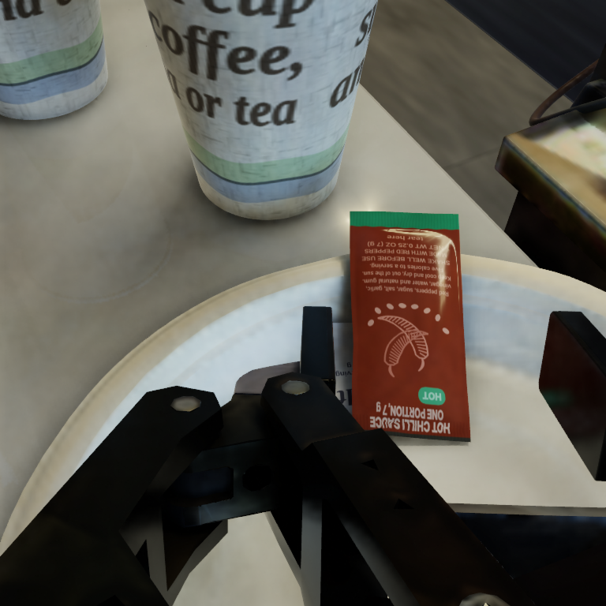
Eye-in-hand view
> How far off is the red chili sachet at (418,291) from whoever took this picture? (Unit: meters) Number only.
0.221
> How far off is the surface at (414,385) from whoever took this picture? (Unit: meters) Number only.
0.212
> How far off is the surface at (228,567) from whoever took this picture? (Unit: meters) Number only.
0.187
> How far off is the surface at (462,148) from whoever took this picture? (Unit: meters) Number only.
1.630
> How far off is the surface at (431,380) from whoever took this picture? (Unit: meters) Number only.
0.213
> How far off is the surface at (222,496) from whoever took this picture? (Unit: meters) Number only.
0.117
